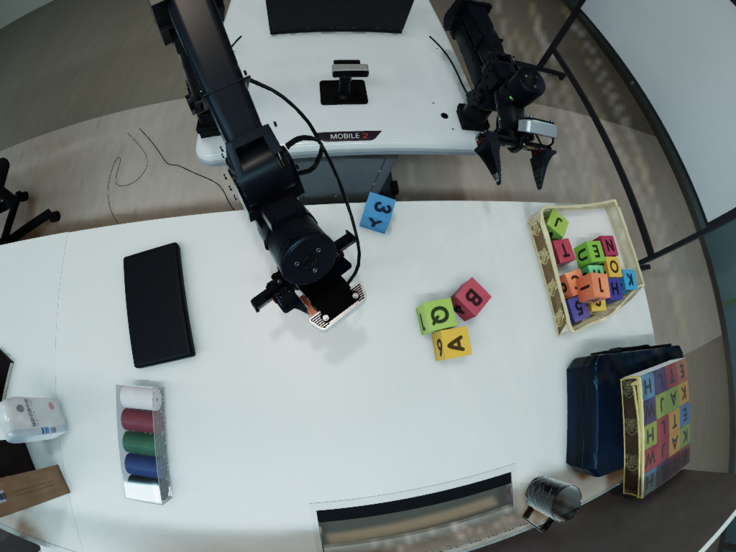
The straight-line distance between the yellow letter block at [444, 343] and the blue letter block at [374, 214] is 0.25 metres.
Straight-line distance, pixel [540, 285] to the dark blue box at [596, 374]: 0.22 metres.
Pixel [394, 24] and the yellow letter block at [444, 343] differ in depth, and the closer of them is the yellow letter block at [444, 343].
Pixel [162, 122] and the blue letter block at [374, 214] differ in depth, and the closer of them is the blue letter block at [374, 214].
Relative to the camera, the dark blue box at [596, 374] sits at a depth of 0.53 metres.
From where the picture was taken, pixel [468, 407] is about 0.57 metres away.
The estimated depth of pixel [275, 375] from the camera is 0.54 metres.
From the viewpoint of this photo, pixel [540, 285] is 0.66 metres away.
